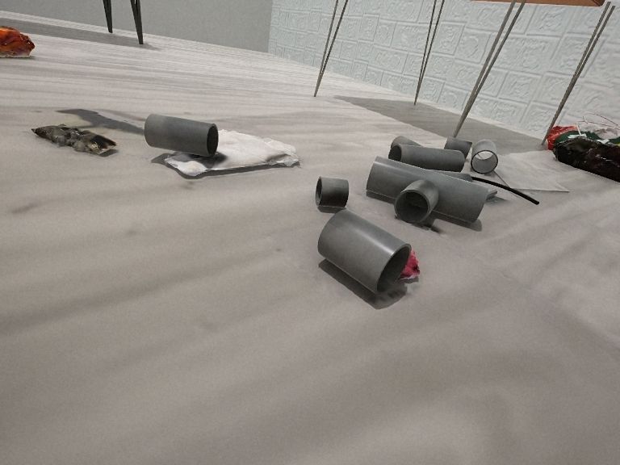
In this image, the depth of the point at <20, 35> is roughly 58 centimeters.
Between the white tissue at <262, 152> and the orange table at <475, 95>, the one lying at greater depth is the orange table.
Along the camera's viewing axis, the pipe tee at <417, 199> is 30 centimeters out.
